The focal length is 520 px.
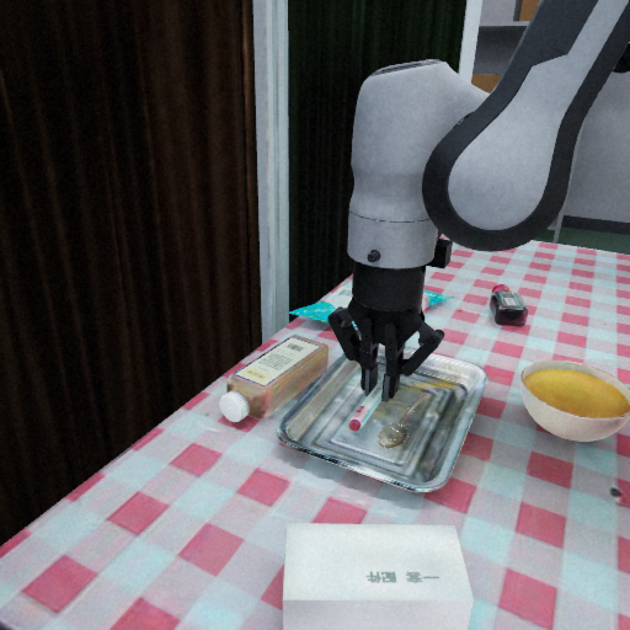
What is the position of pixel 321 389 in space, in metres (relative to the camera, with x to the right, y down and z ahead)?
(0.008, 0.089, 0.619)

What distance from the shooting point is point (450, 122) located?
45.0 centimetres

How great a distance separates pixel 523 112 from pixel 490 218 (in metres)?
0.071

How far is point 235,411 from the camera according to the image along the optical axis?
57.8 cm

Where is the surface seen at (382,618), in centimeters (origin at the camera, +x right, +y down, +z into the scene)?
(4.5, 20.4, 34.9)

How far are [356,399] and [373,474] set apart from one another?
0.156m

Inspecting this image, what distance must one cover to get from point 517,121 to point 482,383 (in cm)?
36.4

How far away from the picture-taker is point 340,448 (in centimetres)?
55.3

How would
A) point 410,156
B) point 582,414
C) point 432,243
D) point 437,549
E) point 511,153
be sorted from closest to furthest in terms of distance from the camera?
point 511,153 < point 437,549 < point 410,156 < point 432,243 < point 582,414

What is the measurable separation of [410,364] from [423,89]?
0.899 ft

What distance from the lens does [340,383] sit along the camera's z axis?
65.7 centimetres

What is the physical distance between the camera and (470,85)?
1.451ft

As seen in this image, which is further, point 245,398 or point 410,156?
point 245,398

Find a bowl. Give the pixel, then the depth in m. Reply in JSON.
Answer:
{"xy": [578, 398], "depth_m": 0.578}

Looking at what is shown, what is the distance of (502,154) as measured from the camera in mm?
348

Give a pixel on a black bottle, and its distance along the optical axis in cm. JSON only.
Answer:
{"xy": [502, 300], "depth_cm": 83.4}

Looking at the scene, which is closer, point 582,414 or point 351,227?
point 351,227

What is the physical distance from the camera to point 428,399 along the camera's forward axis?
2.100 ft

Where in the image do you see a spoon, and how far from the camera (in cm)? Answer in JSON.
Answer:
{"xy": [391, 433], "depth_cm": 57.5}

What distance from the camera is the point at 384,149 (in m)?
0.450
